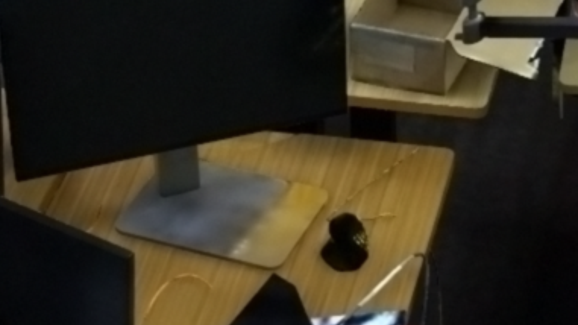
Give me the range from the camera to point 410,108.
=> 4.73 m
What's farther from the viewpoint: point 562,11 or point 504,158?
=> point 504,158
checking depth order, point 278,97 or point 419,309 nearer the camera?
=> point 278,97
